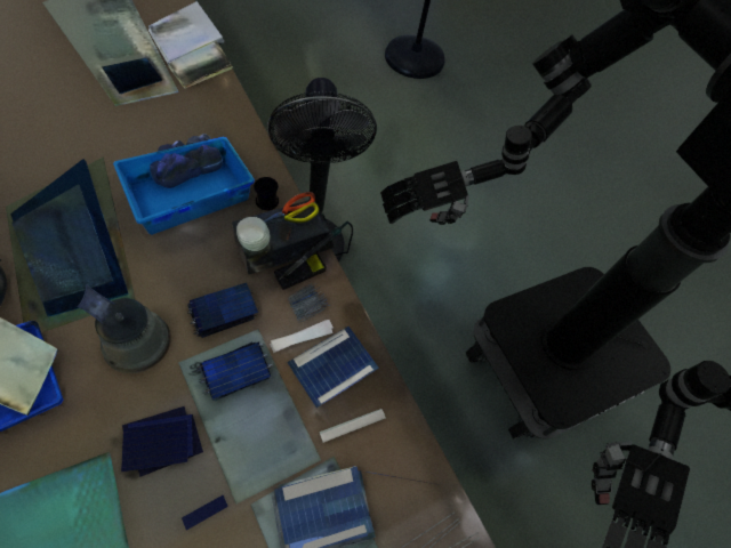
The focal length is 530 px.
Looking through the camera, the pale mat at pixel (248, 427) is about 1.4 m away.
Seen from the camera, the blue solar panel at pixel (336, 369) lies at a depth of 1.5 m.
From the lens, the blue bin at pixel (183, 206) is about 1.6 m away.
From the lens, the stacked solar panel at pixel (346, 510) is about 1.3 m away.
From the viewpoint of this photo, the round grey container at pixel (129, 332) is 1.3 m away.
In this image, the depth of the standing fan at pixel (313, 115) is roughly 1.8 m.
From the lens, the spot at pixel (376, 234) is about 2.7 m away.
